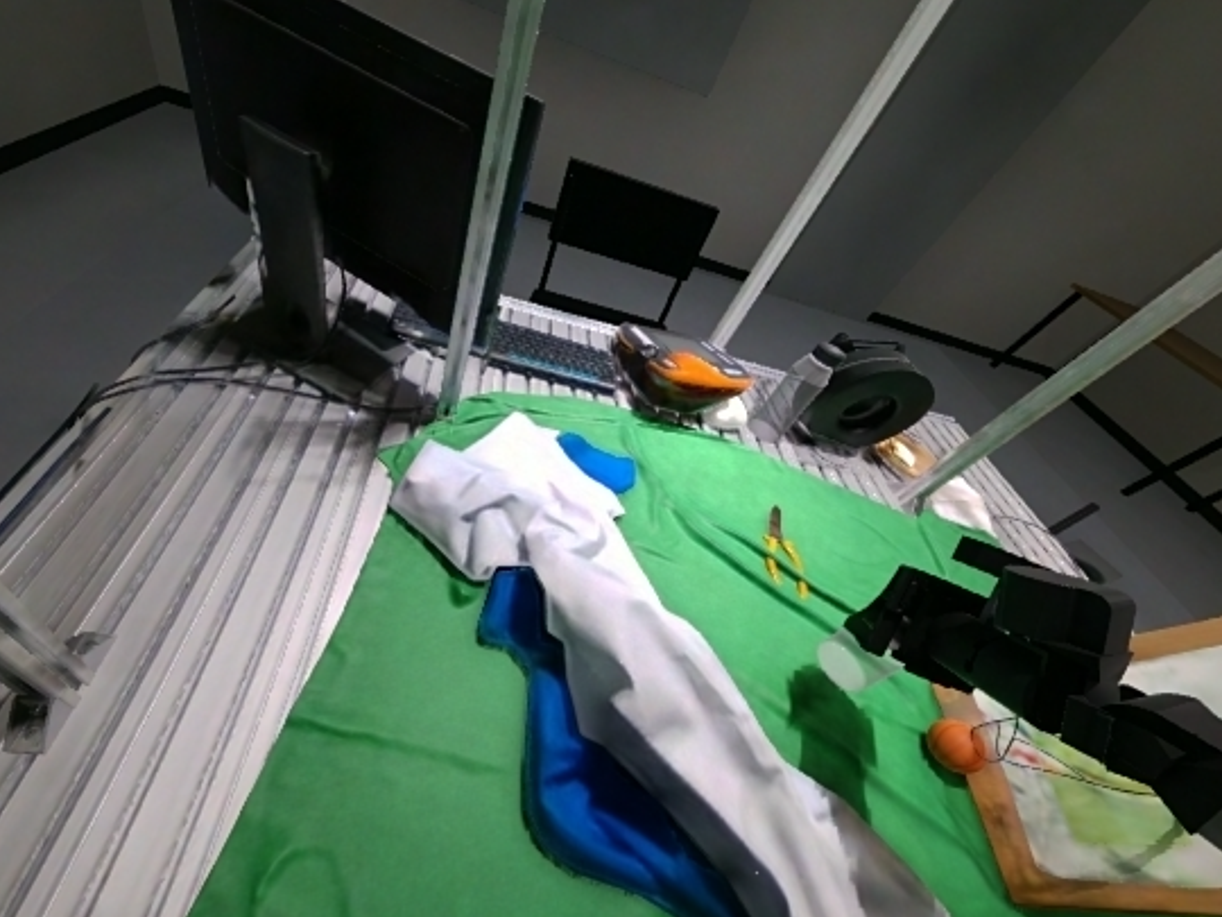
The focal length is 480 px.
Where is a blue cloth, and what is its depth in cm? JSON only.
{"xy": [564, 795], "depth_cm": 46.8}
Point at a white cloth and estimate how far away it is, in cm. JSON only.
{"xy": [637, 657], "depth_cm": 52.7}
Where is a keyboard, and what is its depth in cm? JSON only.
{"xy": [508, 345], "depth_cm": 93.3}
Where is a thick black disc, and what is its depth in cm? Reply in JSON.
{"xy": [867, 415], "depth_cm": 104.7}
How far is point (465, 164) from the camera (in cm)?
54.7
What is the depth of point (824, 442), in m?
1.04
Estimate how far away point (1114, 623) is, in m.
0.35
